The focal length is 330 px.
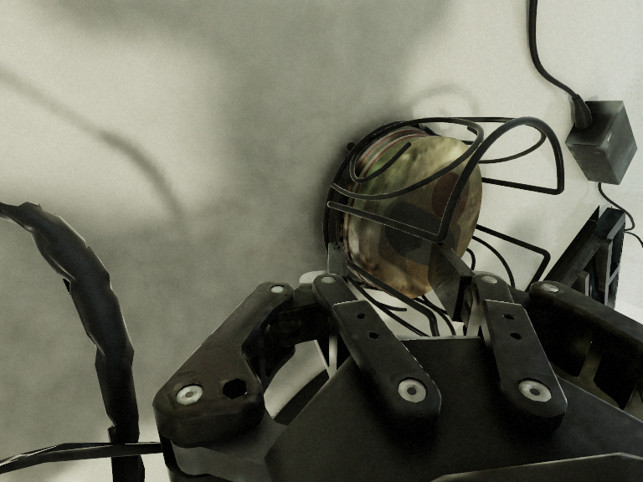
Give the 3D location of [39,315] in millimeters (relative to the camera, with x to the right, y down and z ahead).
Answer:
(-115, 30, 135)

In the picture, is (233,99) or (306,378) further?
(306,378)

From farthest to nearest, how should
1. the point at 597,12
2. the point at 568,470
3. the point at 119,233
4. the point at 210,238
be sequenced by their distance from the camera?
the point at 597,12
the point at 210,238
the point at 119,233
the point at 568,470

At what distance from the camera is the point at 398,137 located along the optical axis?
0.194 m

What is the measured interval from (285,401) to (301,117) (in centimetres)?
18.8

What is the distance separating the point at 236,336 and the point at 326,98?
136 millimetres

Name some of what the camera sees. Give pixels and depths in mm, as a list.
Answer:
- wire coaster holder (544,130): 154 mm
- black power adapter (608,138): 326 mm

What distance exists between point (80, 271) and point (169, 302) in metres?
0.085

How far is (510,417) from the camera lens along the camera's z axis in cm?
6.9

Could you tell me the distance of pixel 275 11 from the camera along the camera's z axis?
149 millimetres

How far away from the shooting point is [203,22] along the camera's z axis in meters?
0.135

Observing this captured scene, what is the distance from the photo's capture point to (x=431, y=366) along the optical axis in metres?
0.085

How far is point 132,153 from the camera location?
0.135 metres

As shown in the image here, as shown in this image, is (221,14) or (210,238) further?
(210,238)

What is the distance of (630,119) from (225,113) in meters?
0.538

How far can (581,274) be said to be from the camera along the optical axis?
43.7 centimetres

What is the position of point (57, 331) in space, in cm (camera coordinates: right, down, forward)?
(-11.2, 3.8, 14.1)

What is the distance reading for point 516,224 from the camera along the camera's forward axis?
1.137 feet
